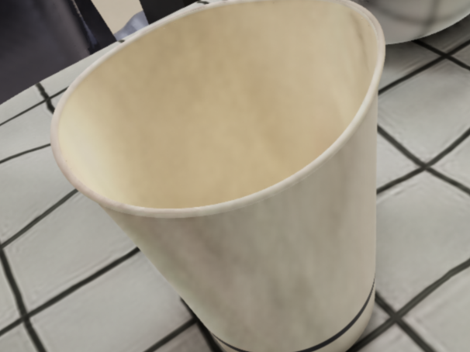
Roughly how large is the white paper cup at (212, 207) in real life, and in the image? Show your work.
True span ≈ 8.6 cm
Endpoints: (207, 328), (221, 0)
Apparent span = √((221 − 207)² + (328 − 0)²) = 328 px
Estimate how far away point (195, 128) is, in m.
0.182
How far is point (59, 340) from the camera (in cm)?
20.2
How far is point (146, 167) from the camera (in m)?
0.173
